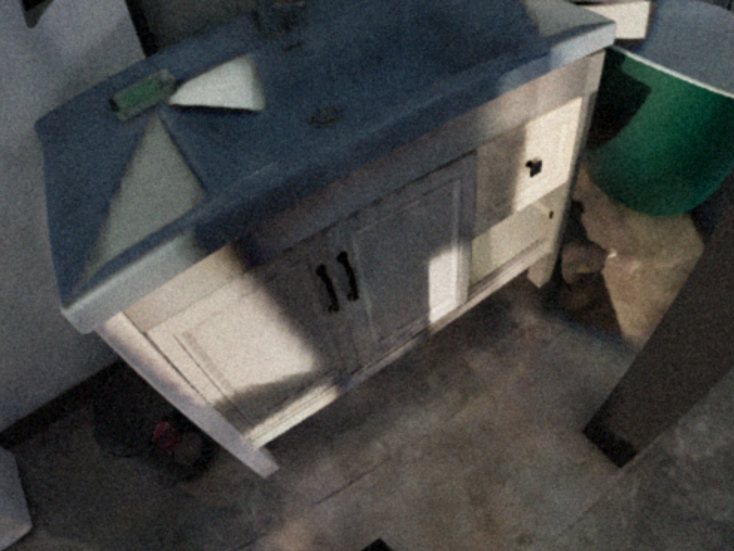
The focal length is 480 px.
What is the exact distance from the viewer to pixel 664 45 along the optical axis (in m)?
1.597

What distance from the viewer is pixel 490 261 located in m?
1.174

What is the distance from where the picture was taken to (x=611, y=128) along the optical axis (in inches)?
44.48

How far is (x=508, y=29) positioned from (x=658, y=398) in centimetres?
73.5

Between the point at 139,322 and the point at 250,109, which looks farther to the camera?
the point at 250,109

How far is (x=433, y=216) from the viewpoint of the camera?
0.827m

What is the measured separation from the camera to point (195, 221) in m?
0.531

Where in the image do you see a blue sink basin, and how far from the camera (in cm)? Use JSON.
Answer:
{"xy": [240, 137], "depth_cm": 86.2}

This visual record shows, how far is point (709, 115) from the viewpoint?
0.874m

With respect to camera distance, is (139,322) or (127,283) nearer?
(127,283)

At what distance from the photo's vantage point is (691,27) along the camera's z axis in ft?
5.022

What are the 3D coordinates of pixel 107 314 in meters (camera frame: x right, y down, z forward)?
(-0.306, 0.048, 0.511)

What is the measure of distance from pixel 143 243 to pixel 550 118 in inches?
27.86

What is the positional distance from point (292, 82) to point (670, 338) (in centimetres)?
82.5

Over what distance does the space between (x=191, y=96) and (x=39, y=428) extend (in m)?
1.173

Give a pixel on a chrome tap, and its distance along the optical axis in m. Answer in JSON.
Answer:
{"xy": [270, 12], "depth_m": 0.808}

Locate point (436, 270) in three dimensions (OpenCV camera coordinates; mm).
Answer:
(139, -10, 948)

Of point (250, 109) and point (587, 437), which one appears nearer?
point (250, 109)

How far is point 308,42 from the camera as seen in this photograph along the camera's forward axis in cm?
86.7
